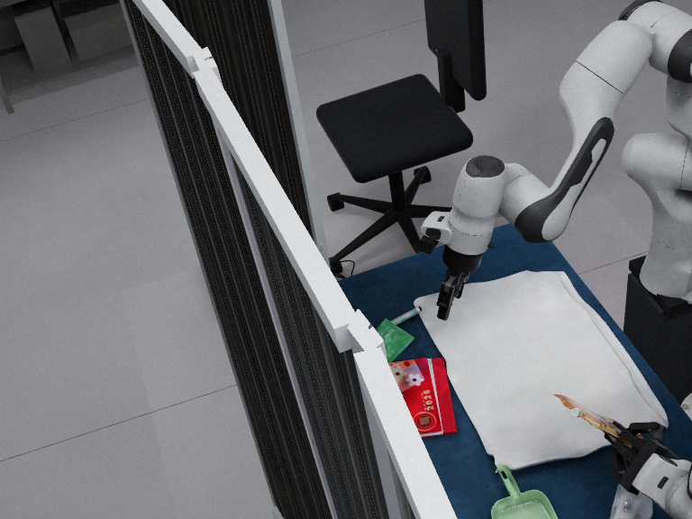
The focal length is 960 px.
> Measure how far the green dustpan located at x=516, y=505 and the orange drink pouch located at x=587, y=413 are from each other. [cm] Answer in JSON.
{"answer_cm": 27}
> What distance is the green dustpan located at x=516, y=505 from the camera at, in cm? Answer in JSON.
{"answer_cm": 189}
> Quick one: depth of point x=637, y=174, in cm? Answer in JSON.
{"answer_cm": 203}
